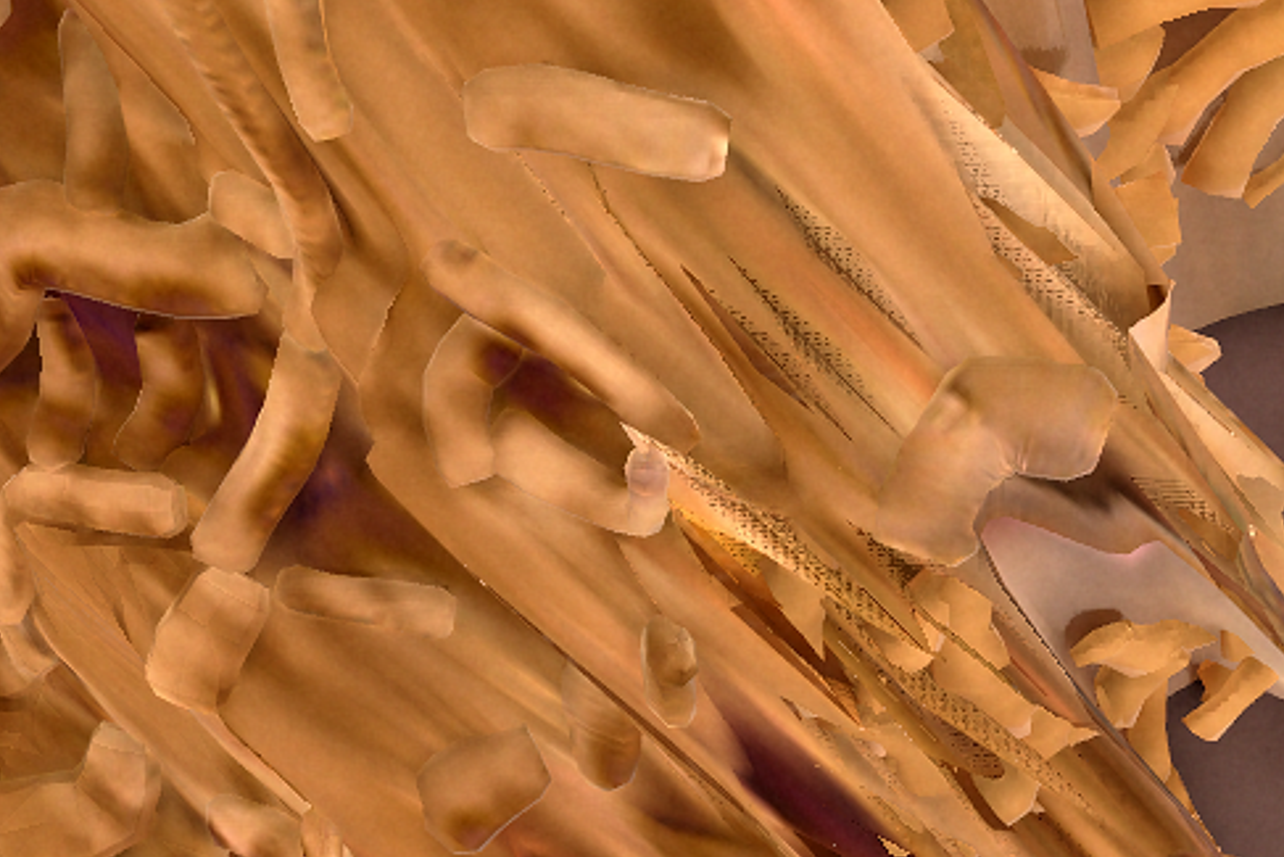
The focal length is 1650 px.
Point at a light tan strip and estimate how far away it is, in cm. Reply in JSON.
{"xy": [700, 133], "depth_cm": 23.0}
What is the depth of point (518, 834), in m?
0.345
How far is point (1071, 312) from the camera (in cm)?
27.8
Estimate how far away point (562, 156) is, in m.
0.240
